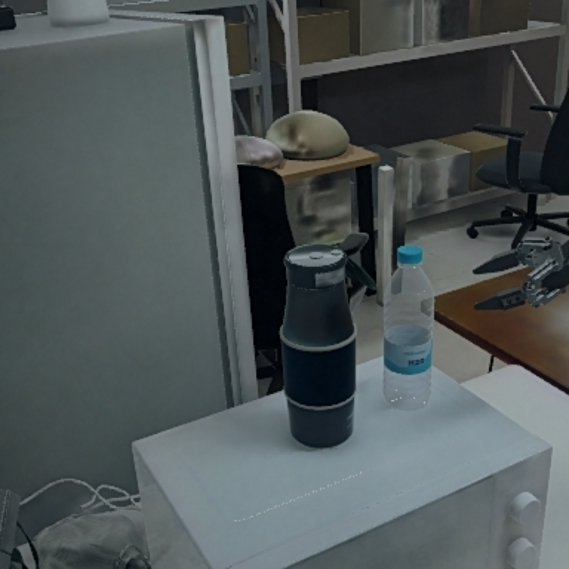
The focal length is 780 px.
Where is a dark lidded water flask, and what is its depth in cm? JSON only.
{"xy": [322, 366], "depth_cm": 93.4}
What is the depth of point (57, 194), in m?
1.144
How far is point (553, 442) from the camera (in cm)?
140.4
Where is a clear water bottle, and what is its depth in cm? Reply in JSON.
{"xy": [400, 387], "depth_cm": 103.9}
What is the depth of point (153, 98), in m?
1.192
